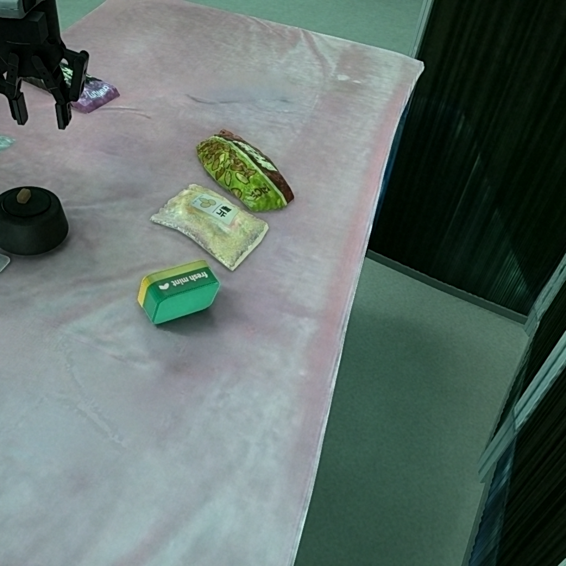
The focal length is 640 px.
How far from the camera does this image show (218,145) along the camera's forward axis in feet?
3.400

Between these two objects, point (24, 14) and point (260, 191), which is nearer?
point (24, 14)

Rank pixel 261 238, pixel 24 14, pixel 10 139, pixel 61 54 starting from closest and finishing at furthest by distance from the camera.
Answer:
pixel 24 14 < pixel 61 54 < pixel 261 238 < pixel 10 139

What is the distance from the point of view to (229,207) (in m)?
0.931

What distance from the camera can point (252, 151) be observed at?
1.042m

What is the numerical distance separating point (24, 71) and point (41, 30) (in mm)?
115

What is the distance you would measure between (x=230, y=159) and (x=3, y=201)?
34.3 centimetres

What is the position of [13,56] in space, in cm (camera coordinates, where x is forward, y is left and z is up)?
(76.3, 31.9, 26.9)

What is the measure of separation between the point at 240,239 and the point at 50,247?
25.4 centimetres

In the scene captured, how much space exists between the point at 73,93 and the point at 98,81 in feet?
1.260

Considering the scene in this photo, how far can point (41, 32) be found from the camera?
2.259 ft

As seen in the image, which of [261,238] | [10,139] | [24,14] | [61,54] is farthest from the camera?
[10,139]

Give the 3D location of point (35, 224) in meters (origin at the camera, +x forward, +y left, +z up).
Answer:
(0.814, 0.312, 0.074)

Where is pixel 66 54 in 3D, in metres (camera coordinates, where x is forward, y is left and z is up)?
(0.774, 0.260, 0.275)

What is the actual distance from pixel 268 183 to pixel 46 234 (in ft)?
1.106

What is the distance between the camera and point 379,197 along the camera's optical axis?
1056mm

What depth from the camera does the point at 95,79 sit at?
1.162m

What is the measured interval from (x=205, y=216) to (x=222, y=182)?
0.108m

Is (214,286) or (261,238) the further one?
(261,238)

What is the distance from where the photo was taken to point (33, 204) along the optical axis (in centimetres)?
82.5

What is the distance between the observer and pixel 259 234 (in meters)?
0.929

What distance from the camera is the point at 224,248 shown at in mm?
892

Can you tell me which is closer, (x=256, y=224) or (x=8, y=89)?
(x=8, y=89)
